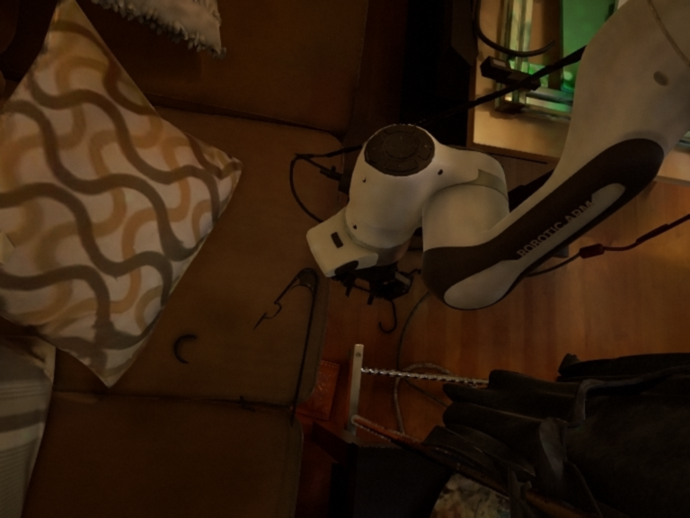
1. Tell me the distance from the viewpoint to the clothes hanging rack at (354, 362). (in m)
1.38 m.
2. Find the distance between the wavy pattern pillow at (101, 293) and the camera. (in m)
0.80 m.
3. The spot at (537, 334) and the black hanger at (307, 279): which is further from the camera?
The spot at (537, 334).
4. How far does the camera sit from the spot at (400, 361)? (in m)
1.53 m.
